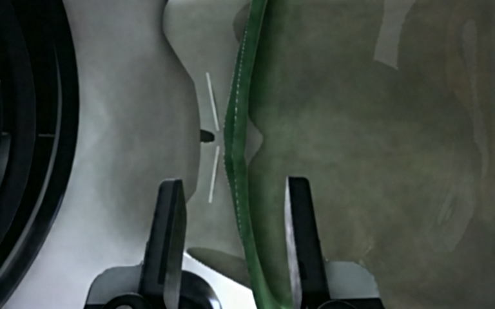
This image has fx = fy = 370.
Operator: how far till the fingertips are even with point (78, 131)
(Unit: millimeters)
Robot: 59 mm
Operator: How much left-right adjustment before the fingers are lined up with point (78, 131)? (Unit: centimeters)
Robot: left by 7.8 cm
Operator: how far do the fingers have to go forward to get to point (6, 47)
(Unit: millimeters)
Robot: 54 mm
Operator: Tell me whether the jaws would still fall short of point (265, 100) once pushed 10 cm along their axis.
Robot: no
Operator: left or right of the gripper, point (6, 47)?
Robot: left
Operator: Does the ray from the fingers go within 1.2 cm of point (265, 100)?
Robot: no
